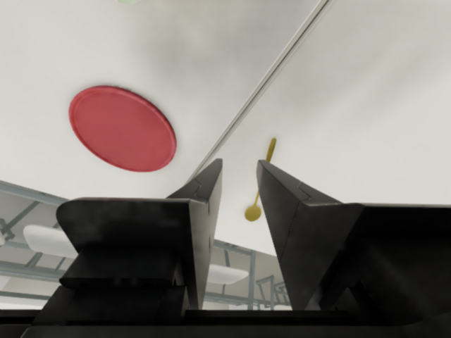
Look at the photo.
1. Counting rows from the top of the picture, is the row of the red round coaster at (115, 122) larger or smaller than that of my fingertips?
The row number is smaller for the red round coaster at (115, 122).
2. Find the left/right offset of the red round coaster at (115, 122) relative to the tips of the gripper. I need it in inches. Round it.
To line the gripper up with the red round coaster at (115, 122), it needs to move 4 inches left.
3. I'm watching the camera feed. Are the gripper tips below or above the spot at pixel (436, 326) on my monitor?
In the frame, the gripper tips are above the spot at pixel (436, 326).
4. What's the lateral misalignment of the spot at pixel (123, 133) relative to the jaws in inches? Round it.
Lining my fingers up with the spot at pixel (123, 133) takes a sideways move of 4 inches left.
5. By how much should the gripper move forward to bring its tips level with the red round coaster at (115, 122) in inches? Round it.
Along the tool axis, the red round coaster at (115, 122) sits beyond the tool tip by 2 inches.
